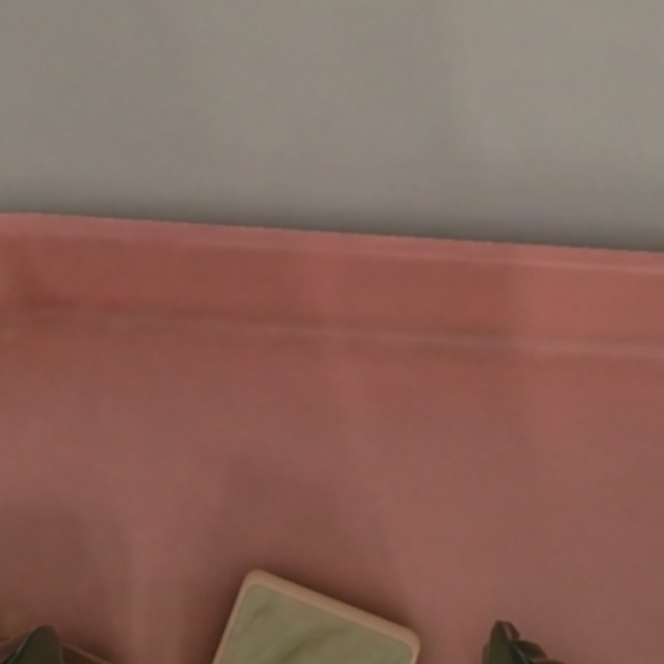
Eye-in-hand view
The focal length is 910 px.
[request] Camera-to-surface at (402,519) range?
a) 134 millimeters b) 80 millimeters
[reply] a
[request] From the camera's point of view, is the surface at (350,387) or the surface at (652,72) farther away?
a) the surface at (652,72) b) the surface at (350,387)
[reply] a
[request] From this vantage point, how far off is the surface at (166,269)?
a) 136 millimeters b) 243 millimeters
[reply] a
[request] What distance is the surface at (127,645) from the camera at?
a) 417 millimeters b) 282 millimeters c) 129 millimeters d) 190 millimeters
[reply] c
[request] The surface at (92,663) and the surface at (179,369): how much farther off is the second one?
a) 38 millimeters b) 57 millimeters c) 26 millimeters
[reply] c
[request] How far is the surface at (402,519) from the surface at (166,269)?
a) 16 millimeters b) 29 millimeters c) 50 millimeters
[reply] c
